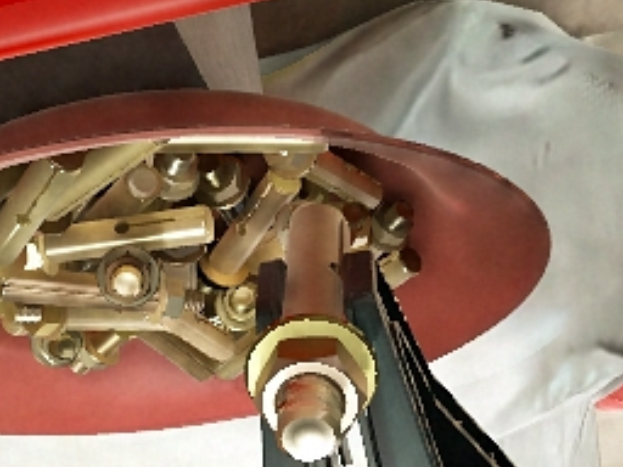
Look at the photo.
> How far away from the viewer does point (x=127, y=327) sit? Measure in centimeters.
33.5 centimeters
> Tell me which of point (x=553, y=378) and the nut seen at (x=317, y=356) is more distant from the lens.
point (x=553, y=378)
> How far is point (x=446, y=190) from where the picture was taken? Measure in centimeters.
28.6 centimeters
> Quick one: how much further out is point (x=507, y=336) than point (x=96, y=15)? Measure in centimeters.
28.0 centimeters
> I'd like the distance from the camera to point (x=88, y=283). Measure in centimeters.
30.1 centimeters
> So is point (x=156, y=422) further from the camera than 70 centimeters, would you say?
no
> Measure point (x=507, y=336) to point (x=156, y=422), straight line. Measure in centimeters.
15.7 centimeters
